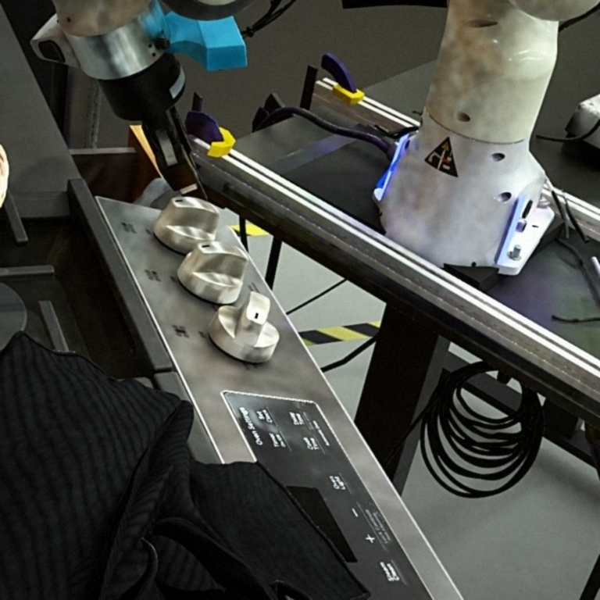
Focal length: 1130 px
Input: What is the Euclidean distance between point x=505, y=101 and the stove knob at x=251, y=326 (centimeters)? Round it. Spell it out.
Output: Forty-one centimetres.
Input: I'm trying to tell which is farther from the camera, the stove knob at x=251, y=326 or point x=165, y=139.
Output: Point x=165, y=139.
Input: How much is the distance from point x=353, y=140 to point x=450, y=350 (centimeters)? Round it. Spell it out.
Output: One hundred nineteen centimetres.
